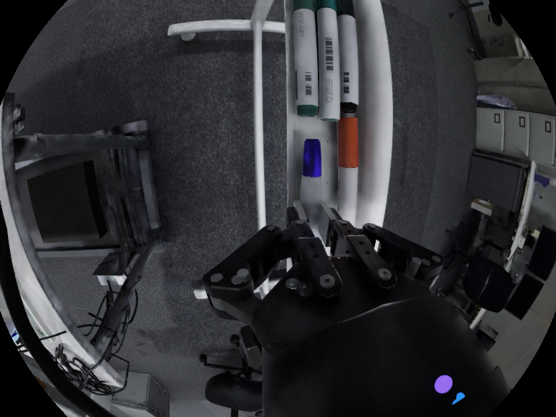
Find the depth of the black office chair @ x=226, y=394. Answer in centimetres. Leave out the unit.
=> 95.0
What's farther from the viewpoint: the red marker @ x=350, y=189 or the green marker @ x=304, y=95?
=> red marker
Now determine: the surface at x=355, y=244 or the surface at x=432, y=142, which is farther from the camera?
=> surface at x=432, y=142
Is the surface at x=384, y=247 further away from the camera than the surface at x=133, y=341? (Y/N)
=> N.
